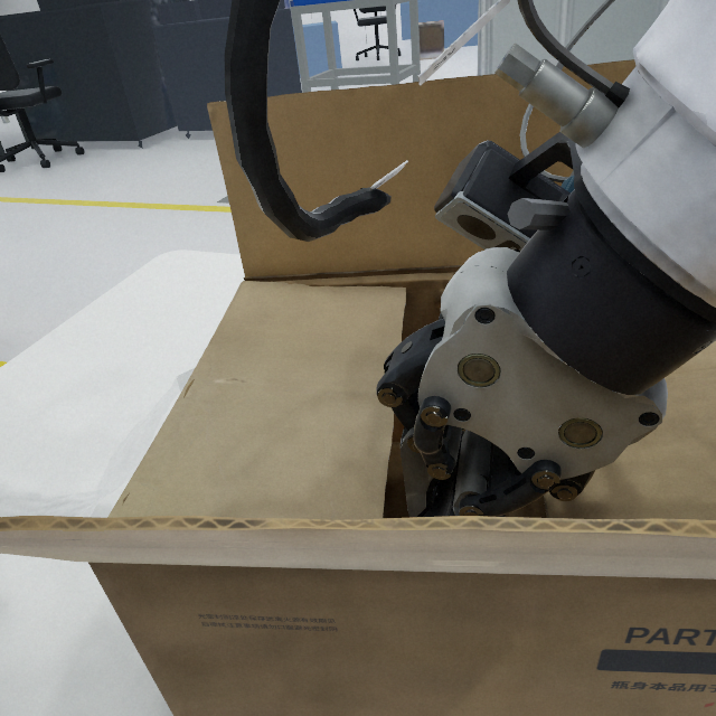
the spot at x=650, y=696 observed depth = 0.256 m.
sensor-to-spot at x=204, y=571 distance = 0.232 m.
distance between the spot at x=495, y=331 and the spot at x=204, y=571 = 0.150 m.
